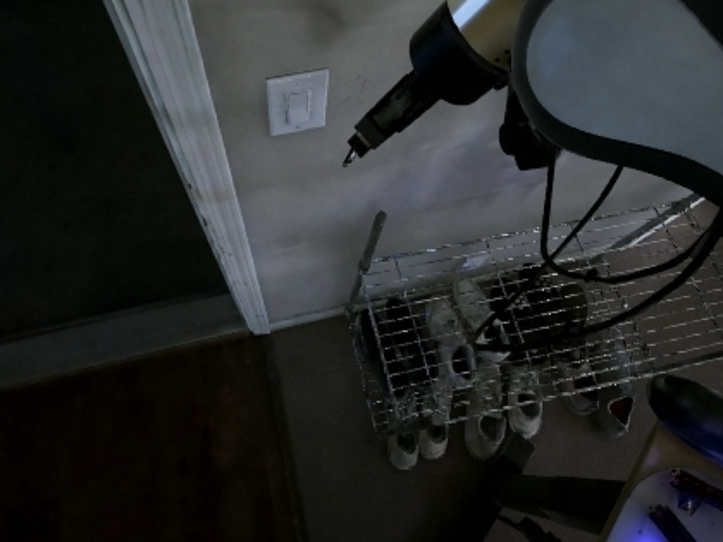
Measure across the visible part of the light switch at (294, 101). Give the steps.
Physical size ~ 7.7 cm
Endpoints: (268, 106), (326, 97)
Apparent size = sqrt((326 - 268)**2 + (106 - 97)**2) = 59 px
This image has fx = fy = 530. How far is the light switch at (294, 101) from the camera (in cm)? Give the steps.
Distance = focal length * physical size / apparent size = 530 * 7.7 / 59 = 69.2 cm
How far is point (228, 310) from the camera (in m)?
1.808
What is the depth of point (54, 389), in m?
1.700
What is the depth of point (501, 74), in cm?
38.4
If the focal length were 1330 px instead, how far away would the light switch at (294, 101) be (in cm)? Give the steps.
Distance = focal length * physical size / apparent size = 1330 * 7.7 / 59 = 173.6 cm
